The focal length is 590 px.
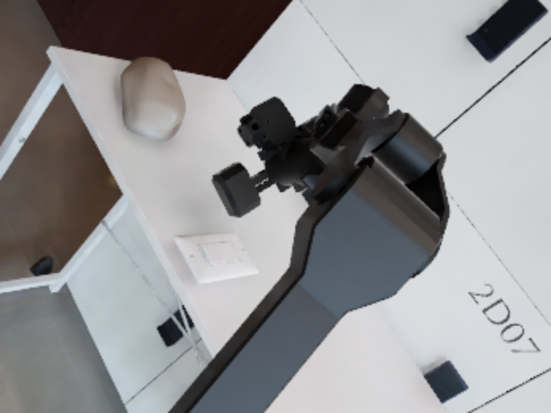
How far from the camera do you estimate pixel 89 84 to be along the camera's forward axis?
86.3 centimetres

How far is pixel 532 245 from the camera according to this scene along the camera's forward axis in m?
0.87

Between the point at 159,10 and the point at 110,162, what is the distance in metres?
1.30

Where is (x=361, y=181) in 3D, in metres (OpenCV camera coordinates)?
(0.051, -0.015, 0.350)

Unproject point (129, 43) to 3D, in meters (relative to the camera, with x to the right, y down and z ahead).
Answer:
(-0.508, -0.565, 2.036)

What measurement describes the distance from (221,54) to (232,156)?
2.892ft

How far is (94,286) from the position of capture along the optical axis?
147.0cm

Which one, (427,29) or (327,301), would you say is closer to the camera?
(327,301)

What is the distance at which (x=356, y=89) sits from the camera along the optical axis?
696mm

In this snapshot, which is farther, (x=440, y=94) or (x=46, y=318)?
(x=46, y=318)

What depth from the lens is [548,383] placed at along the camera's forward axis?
86.3 cm

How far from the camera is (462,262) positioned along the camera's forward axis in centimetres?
92.9

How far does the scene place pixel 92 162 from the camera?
1950 mm

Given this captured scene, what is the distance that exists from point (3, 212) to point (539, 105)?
1.34 metres

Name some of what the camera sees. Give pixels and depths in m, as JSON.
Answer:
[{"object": "light switch", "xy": [227, 262], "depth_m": 0.753}]

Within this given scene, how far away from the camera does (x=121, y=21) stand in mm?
2054

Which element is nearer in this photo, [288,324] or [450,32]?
[288,324]

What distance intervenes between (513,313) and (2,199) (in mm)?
1336
